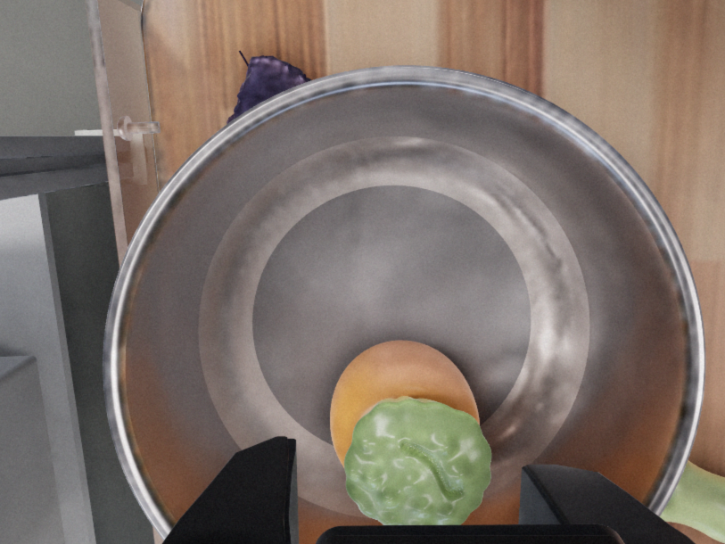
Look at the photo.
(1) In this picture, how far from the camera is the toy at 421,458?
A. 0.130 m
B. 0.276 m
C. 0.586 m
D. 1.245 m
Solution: A
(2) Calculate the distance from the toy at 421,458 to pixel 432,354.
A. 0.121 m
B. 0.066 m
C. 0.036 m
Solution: C
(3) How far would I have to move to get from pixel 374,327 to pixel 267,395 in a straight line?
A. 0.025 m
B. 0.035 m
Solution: B
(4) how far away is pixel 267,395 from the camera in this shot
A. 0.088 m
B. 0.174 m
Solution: B
